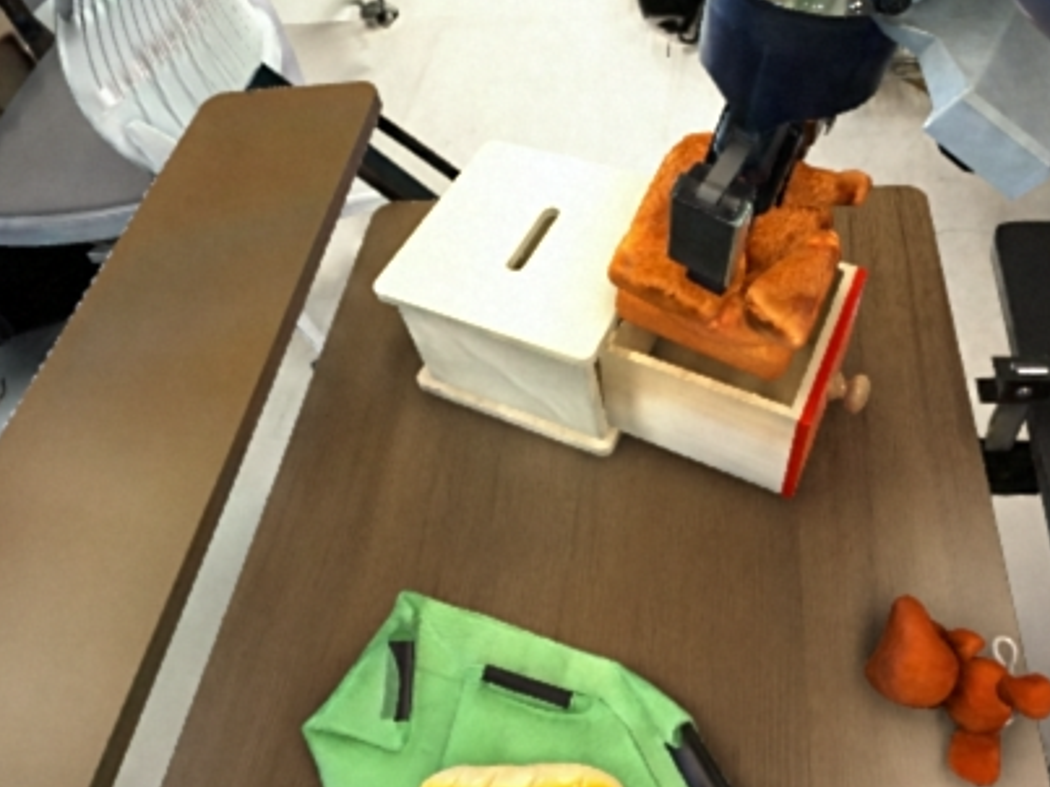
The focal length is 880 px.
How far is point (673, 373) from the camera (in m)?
0.483
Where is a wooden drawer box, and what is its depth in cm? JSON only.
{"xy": [532, 261], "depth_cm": 53.3}
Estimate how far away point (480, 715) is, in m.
0.463
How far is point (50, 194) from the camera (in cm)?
128.3
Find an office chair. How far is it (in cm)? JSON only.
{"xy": [92, 149], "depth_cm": 132.1}
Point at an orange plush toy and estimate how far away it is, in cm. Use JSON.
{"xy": [939, 658], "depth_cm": 41.4}
